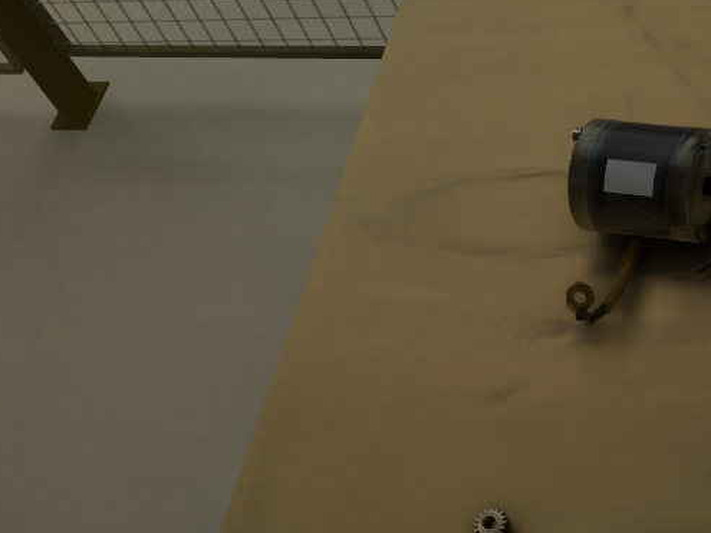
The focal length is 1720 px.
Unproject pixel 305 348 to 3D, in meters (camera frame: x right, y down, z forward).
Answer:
(-0.033, 0.054, 1.123)

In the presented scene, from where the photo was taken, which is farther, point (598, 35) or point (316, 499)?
point (598, 35)

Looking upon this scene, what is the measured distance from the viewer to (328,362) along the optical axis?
110.8 cm

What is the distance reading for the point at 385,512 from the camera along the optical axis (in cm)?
102.3

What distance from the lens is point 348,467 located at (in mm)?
1052

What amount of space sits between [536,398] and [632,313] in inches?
3.10

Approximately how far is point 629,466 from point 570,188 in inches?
6.92

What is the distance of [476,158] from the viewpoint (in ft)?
3.823

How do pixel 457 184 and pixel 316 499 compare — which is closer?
pixel 316 499

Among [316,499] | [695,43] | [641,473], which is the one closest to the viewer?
[641,473]

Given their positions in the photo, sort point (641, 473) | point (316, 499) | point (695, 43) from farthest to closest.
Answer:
point (695, 43), point (316, 499), point (641, 473)

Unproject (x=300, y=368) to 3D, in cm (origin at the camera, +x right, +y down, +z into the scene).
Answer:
(-3.5, 6.6, 111.4)

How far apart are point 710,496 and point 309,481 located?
0.823 ft

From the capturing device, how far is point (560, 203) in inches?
43.83

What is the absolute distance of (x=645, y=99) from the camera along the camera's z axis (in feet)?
3.736

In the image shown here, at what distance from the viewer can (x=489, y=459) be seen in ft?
3.336

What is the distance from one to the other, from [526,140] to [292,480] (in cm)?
28.4

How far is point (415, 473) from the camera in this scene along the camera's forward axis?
1031mm

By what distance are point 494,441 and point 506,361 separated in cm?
5.7

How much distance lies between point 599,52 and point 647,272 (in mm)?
197

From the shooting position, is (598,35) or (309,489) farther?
(598,35)

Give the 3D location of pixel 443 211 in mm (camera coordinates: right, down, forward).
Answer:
(59, -36, 1148)

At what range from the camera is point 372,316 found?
1117mm
